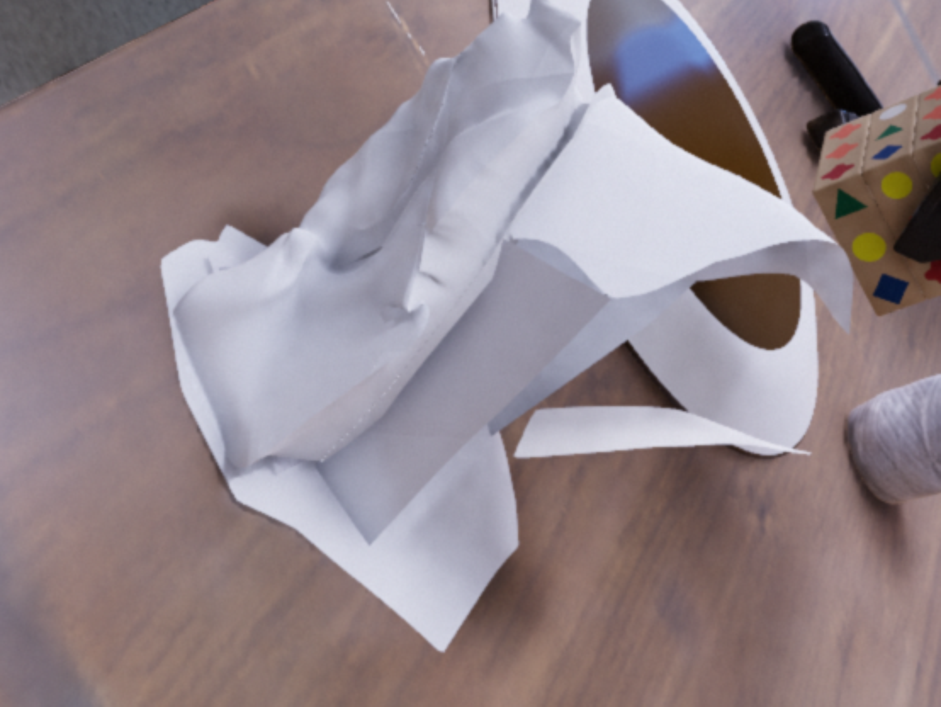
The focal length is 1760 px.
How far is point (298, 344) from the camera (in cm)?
45.9
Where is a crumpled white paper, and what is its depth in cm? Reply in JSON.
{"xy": [425, 296], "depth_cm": 45.0}
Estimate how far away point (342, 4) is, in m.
0.596
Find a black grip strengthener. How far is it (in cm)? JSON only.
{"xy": [829, 68], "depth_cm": 98.5}
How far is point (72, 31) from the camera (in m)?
1.977
